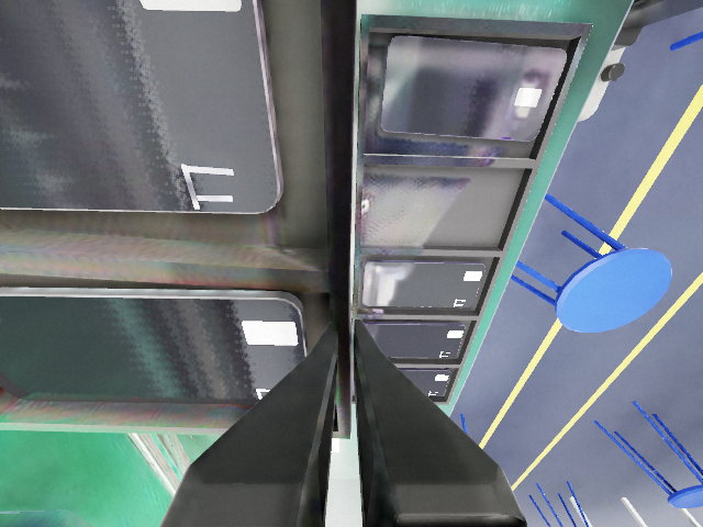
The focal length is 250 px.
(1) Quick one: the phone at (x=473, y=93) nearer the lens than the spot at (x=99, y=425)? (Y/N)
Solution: N
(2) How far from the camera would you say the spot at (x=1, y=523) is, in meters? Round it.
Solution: 0.24 meters
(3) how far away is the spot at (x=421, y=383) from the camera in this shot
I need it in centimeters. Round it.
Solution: 45 centimeters
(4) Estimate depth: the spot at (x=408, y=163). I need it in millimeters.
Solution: 262 millimeters
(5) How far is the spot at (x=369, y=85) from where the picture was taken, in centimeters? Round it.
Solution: 24 centimeters
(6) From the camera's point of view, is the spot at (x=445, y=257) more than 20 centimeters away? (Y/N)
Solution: Y
